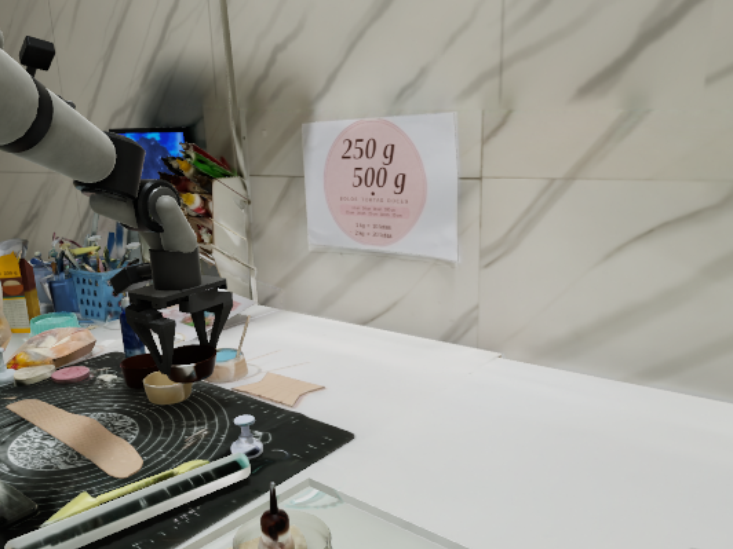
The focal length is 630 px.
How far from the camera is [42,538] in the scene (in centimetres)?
49.1

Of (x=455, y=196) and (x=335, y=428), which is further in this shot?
(x=455, y=196)

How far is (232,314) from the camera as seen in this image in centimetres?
114.5

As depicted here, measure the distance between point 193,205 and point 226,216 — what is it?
75 millimetres

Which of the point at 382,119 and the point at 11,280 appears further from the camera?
the point at 11,280

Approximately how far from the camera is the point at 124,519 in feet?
1.75

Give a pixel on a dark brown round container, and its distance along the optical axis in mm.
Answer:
(189, 359), 781 mm

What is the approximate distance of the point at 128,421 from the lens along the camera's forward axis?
763mm

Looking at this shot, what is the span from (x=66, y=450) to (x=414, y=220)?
2.005 feet

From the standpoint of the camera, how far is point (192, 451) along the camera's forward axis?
0.69 metres

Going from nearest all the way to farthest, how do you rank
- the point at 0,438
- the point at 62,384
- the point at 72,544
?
1. the point at 72,544
2. the point at 0,438
3. the point at 62,384

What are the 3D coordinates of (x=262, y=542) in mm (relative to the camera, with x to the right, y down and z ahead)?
(-73, 188, 430)

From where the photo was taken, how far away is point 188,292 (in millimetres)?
707

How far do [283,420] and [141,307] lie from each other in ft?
0.71

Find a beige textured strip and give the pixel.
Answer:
(115, 461)

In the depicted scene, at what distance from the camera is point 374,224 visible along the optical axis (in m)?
1.08

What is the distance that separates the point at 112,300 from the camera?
1.20 meters

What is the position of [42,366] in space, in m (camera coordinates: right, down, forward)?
(-0.495, 0.140, 0.923)

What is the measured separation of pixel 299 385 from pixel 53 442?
31.8 centimetres
